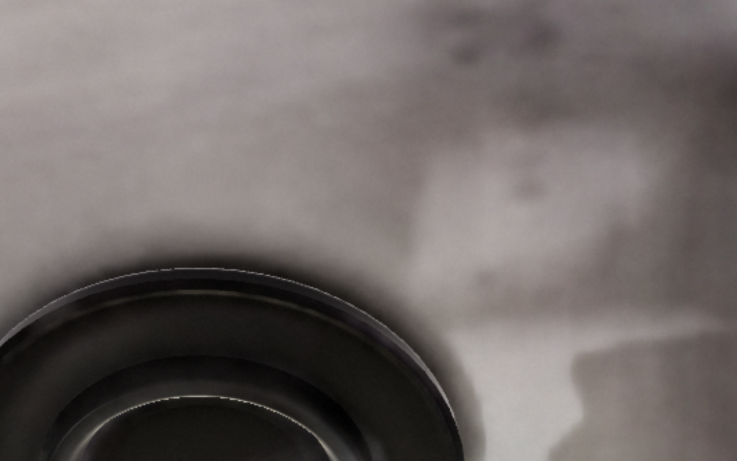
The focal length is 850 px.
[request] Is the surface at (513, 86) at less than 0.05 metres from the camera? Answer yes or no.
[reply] no
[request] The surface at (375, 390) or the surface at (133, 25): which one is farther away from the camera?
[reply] surface at (375, 390)
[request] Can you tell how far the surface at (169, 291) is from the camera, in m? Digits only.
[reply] 0.114
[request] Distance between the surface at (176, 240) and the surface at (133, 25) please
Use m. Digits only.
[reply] 0.033
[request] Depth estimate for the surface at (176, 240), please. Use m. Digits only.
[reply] 0.117
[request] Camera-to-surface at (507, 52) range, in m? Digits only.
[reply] 0.108
